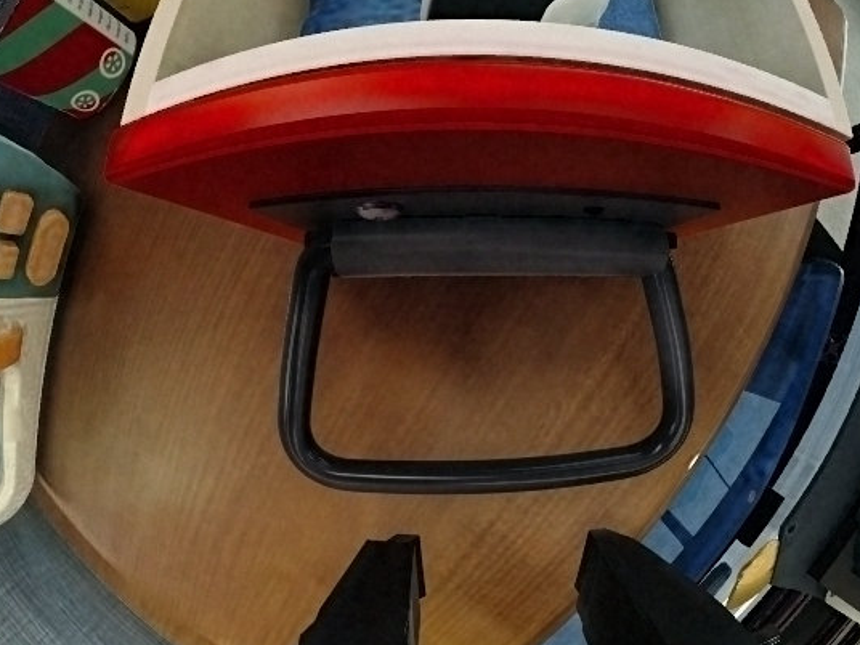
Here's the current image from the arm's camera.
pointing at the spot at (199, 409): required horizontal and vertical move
Shift it 0.112 metres left and 0.020 metres up.
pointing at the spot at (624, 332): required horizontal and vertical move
Shift it 0.045 metres right and 0.051 metres up.
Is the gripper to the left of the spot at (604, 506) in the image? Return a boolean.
True
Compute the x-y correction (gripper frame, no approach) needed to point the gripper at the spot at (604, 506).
The gripper should go 0.043 metres right and 0.013 metres down.
